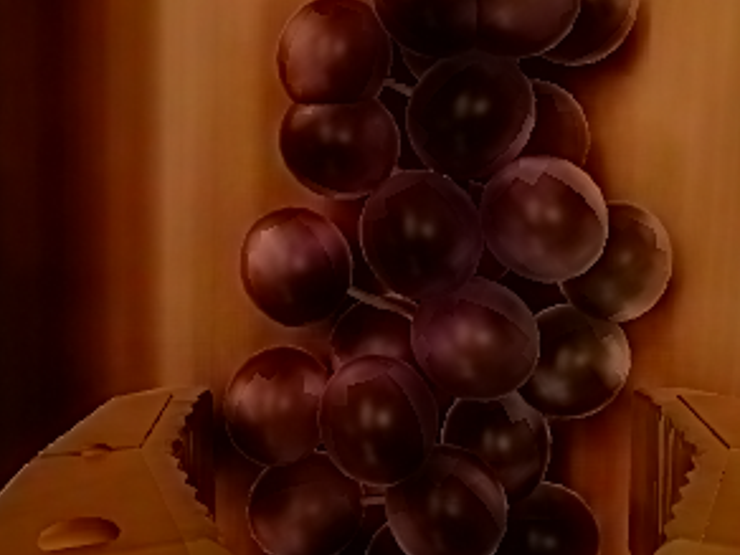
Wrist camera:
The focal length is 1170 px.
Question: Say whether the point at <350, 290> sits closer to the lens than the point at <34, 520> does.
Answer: No.

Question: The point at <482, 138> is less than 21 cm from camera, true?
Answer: Yes.

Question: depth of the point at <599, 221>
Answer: 14.9 cm.

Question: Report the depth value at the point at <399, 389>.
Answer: 15.5 cm.

